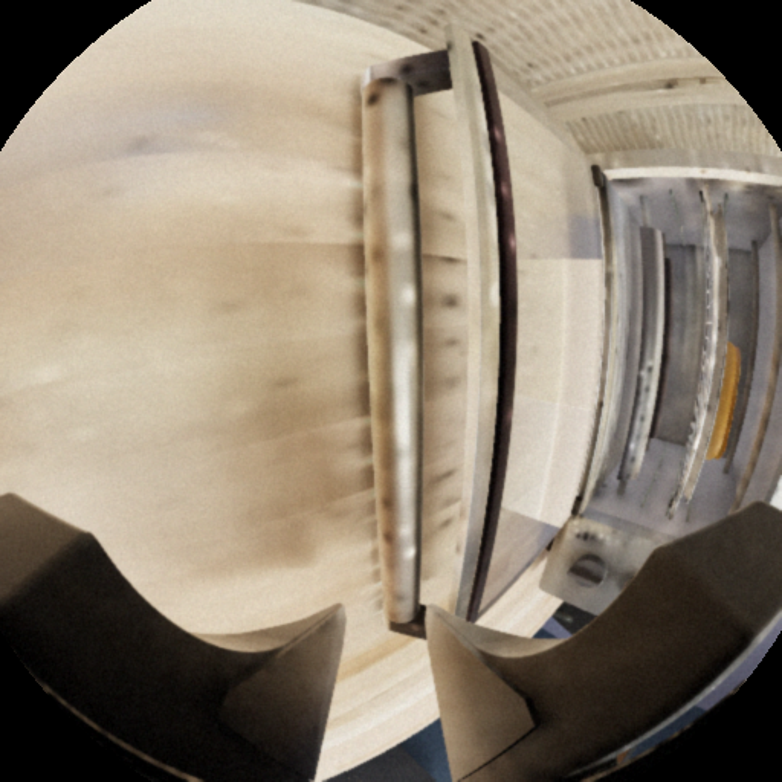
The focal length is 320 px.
Prompt: Gripper-to-spot at pixel <573, 593> alignment offset, please. Answer in centimetres.
Response: right by 18.9 centimetres, then down by 15.0 centimetres

Prompt: How far must you still advance to be level with the spot at pixel <422, 449> in centimetres?
Response: 2.8 centimetres

Prompt: From the wrist cam's point of view, where is the spot at pixel <422, 449> relative to the gripper's aim, horizontally and vertically in centimetres?
Response: right by 1.4 centimetres, then up by 5.9 centimetres

Prompt: How far left/right must the TCP travel to sit in line with the spot at pixel <601, 211> in centimetres?
Response: right by 15.8 centimetres

Prompt: tcp to the spot at pixel <601, 211> along the approach axis, how far
Answer in centimetres.
Response: 11.9 centimetres

Prompt: In gripper-forward terms, how far away is the spot at pixel <573, 593> from the tips in centimetres?
Response: 10.6 centimetres

